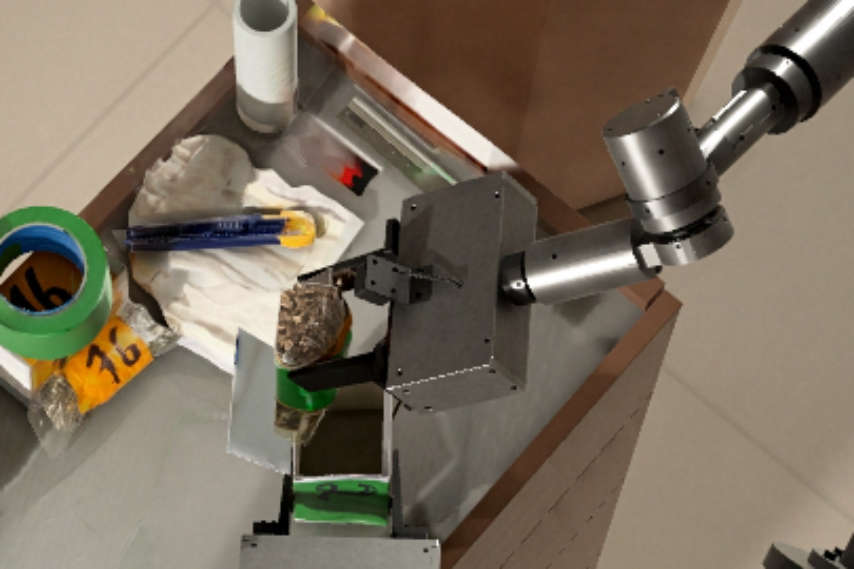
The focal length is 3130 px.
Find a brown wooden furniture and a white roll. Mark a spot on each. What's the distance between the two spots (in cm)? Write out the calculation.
Brown wooden furniture: at (492, 527), depth ≈ 246.5 cm
White roll: at (266, 7), depth ≈ 244.5 cm
Offset across the image ≈ 44.5 cm
Depth offset = 246.5 − 244.5 = 2.0 cm
Distance = √(offset across the image² + depth offset²) = √(44.5² + 2.0²) = 44.5 cm
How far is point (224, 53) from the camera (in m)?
3.69
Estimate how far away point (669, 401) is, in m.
3.55
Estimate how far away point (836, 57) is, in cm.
207.9
